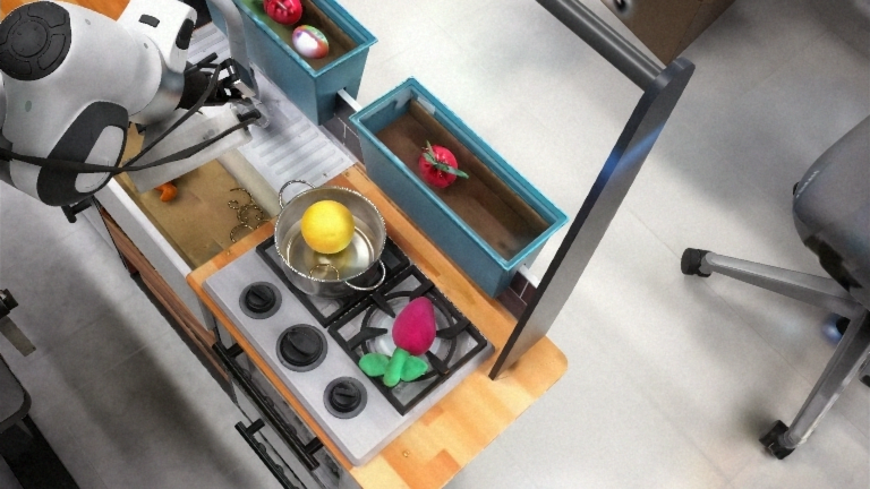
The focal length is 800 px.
<question>From the camera, how far is the stove knob at column 259, row 303?</question>
<answer>945 millimetres</answer>
<question>I'm about to grab the yellow ball at column 330, row 224. How wide is it?</question>
<answer>63 millimetres</answer>
<question>the depth at the red radish at column 445, row 166?</question>
<answer>860 millimetres</answer>
